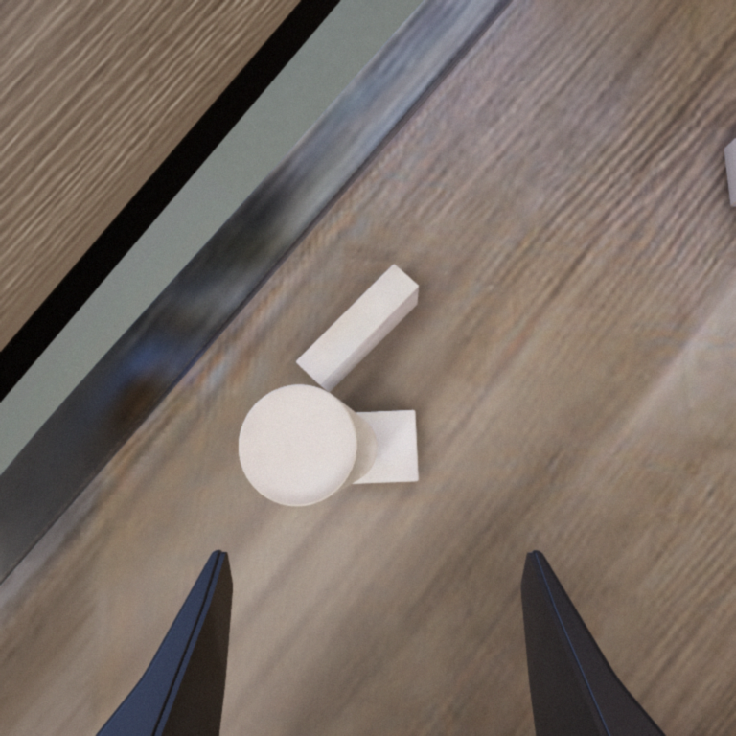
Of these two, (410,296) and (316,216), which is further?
(316,216)

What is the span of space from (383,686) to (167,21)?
25.7 cm

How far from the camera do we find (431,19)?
0.899 feet

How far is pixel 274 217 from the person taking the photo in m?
0.27

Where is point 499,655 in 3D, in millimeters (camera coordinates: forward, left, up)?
(231, -58, -126)

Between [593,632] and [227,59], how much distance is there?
25.5 centimetres

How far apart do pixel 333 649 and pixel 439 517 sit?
7.5 centimetres

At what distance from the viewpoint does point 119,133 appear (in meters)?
0.14

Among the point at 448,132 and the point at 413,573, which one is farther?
the point at 448,132

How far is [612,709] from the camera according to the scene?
0.08 metres

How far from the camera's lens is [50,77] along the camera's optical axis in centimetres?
14.2

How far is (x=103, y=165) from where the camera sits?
0.14 m

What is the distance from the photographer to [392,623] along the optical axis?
0.776ft

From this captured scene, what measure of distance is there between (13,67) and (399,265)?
16.6 cm

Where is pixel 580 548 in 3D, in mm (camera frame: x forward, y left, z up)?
(236, -95, -80)

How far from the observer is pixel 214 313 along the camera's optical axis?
26.0 cm

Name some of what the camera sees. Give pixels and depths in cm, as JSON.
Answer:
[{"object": "wooden cylinder", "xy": [291, 449], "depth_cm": 13.0}, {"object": "wooden block", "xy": [356, 323], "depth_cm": 22.8}]
